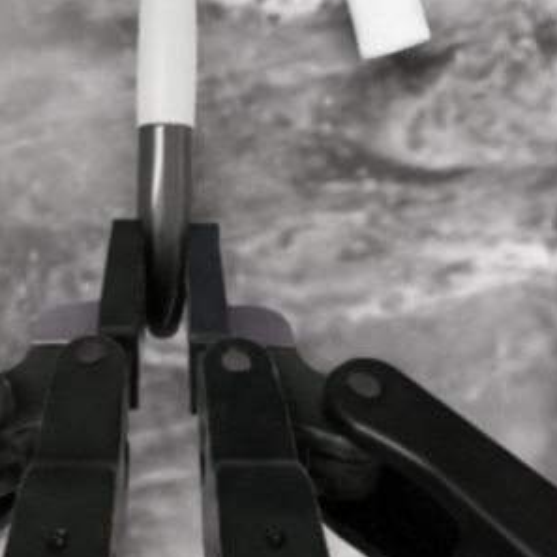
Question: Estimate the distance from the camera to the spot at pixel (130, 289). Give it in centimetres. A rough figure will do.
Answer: The spot at pixel (130, 289) is at a depth of 11 cm.

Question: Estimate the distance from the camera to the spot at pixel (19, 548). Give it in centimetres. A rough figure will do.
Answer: The spot at pixel (19, 548) is at a depth of 6 cm.

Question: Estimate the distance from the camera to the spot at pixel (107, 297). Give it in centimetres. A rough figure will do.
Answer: The spot at pixel (107, 297) is at a depth of 10 cm.

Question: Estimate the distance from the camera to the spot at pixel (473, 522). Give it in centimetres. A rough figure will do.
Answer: The spot at pixel (473, 522) is at a depth of 8 cm.

